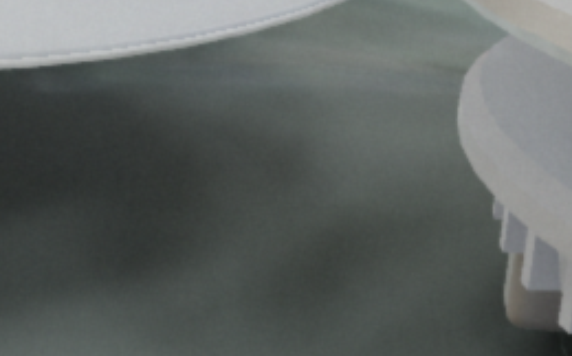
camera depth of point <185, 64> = 0.282 m
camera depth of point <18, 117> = 0.244 m
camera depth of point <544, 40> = 0.127 m
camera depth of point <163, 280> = 0.186 m
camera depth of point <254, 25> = 0.171 m
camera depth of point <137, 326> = 0.173 m
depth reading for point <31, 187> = 0.214 m
